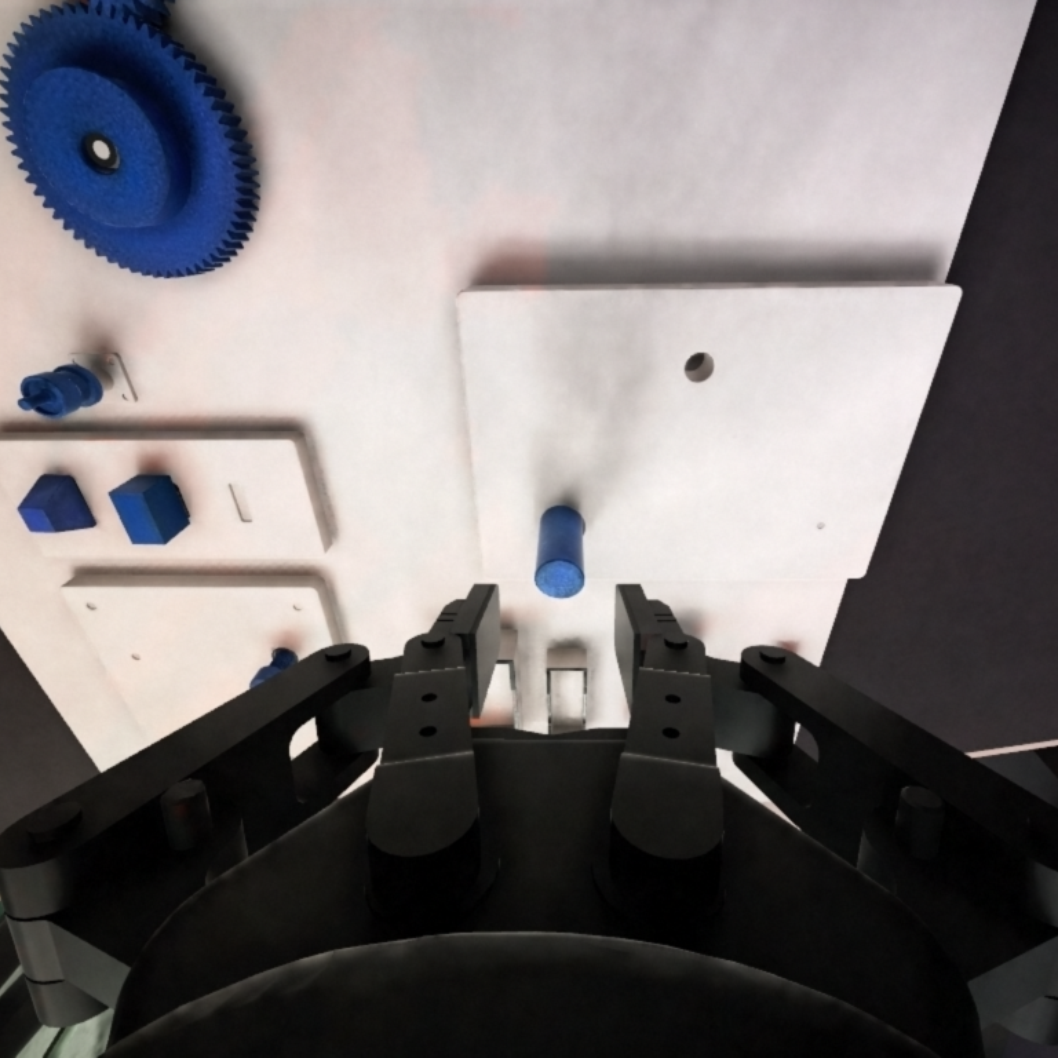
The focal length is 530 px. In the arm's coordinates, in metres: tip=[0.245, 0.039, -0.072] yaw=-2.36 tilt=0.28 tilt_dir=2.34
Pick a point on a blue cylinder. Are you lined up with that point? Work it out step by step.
Blue cylinder: pixel (559, 573)
Spot straight below the gripper: (557, 584)
Offset right in the picture ≈ 0.001 m
Offset up in the picture ≈ 0.004 m
Picture right, in the arm's axes = (cos(yaw), sin(yaw)) = (cos(-2.36), sin(-2.36)) = (-0.710, -0.704)
Picture up, in the arm's axes = (-sin(yaw), cos(yaw)) = (0.704, -0.710)
Move = offset right × picture right + offset up × picture up = 0.001 × (-0.710, -0.704) + 0.004 × (0.704, -0.710) = (0.002, -0.004) m
Goal = tip + move = (0.245, 0.039) + (0.002, -0.004) = (0.247, 0.035) m
Distance to move = √(0.002² + (-0.004)²) = 0.004 m
Lined up (within 0.02 m)? 0.004 < 0.02, so yes
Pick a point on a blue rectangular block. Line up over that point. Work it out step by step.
Blue rectangular block: pixel (139, 511)
Spot straight below the gripper: (557, 584)
Offset right in the picture ≈ -0.148 m
Offset up in the picture ≈ 0.013 m
Picture right, in the arm's axes = (cos(yaw), sin(yaw)) = (cos(-2.36), sin(-2.36)) = (-0.710, -0.704)
Picture up, in the arm's axes = (-sin(yaw), cos(yaw)) = (0.704, -0.710)
Move = offset right × picture right + offset up × picture up = -0.148 × (-0.710, -0.704) + 0.013 × (0.704, -0.710) = (0.114, 0.095) m
Goal = tip + move = (0.245, 0.039) + (0.114, 0.095) = (0.359, 0.134) m
Distance to move = √(0.114² + 0.095²) = 0.148 m
Lined up to begin with (within 0.02 m)? 0.148 ≥ 0.02, so no
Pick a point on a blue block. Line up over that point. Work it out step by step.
Blue block: pixel (58, 513)
Spot straight below the gripper: (557, 584)
Offset right in the picture ≈ -0.182 m
Offset up in the picture ≈ 0.010 m
Picture right, in the arm's axes = (cos(yaw), sin(yaw)) = (cos(-2.36), sin(-2.36)) = (-0.710, -0.704)
Picture up, in the arm's axes = (-sin(yaw), cos(yaw)) = (0.704, -0.710)
Move = offset right × picture right + offset up × picture up = -0.182 × (-0.710, -0.704) + 0.010 × (0.704, -0.710) = (0.136, 0.121) m
Goal = tip + move = (0.245, 0.039) + (0.136, 0.121) = (0.381, 0.160) m
Distance to move = √(0.136² + 0.121²) = 0.182 m
Lined up to begin with (within 0.02 m)? 0.182 ≥ 0.02, so no
